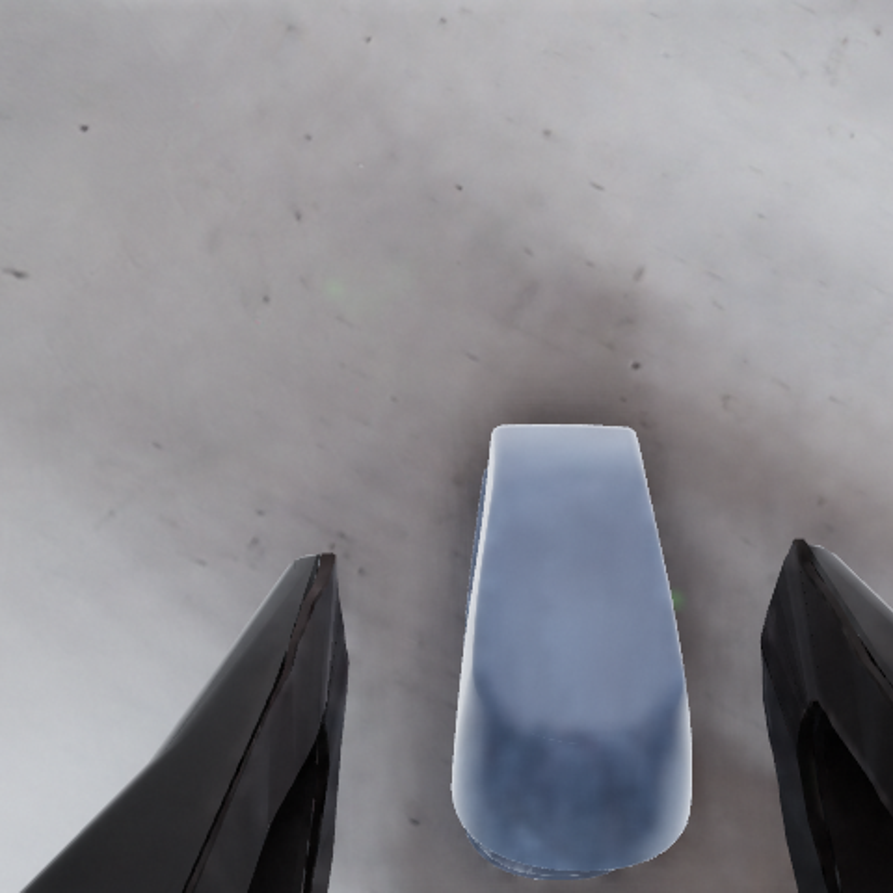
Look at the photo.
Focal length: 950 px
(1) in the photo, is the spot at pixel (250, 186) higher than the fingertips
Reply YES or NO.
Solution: YES.
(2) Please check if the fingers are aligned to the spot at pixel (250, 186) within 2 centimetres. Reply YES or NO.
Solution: NO
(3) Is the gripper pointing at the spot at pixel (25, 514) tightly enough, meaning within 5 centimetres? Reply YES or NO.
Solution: NO
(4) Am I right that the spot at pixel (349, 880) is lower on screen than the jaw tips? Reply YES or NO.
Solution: YES.
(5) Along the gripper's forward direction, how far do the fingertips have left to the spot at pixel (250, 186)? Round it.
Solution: I'd say 9 centimetres.
